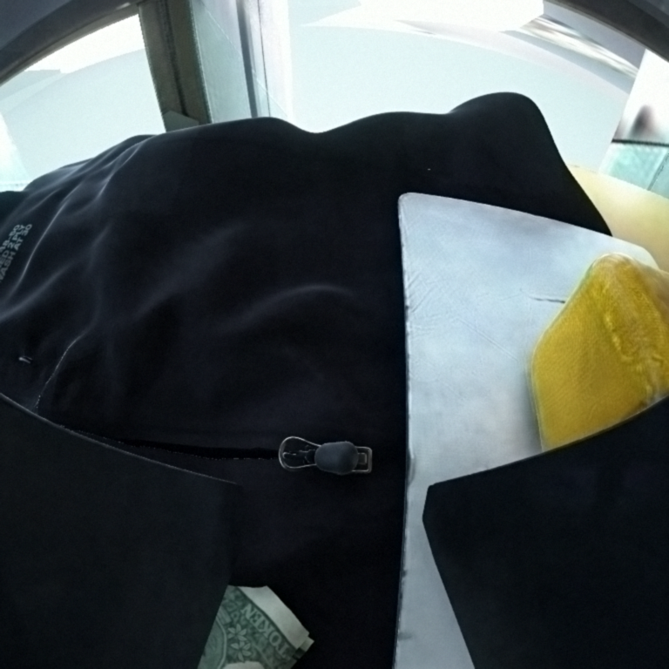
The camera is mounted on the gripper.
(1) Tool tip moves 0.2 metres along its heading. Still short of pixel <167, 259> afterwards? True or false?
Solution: False.
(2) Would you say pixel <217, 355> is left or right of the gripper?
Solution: Left, no doubt.
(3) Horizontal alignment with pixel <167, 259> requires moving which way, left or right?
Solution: Pixel <167, 259>? left.
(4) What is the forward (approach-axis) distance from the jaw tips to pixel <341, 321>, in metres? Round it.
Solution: About 0.07 metres.
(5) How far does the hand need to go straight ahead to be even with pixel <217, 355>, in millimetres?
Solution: About 53 millimetres, forward only.
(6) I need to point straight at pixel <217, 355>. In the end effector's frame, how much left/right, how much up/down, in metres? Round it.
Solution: You'd move 0.04 metres left and 0.02 metres up.
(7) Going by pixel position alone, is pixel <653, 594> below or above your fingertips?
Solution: In the picture, pixel <653, 594> is below the fingertips.
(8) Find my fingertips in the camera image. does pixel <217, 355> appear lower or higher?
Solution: In the camera image, pixel <217, 355> appears higher than the fingertips.
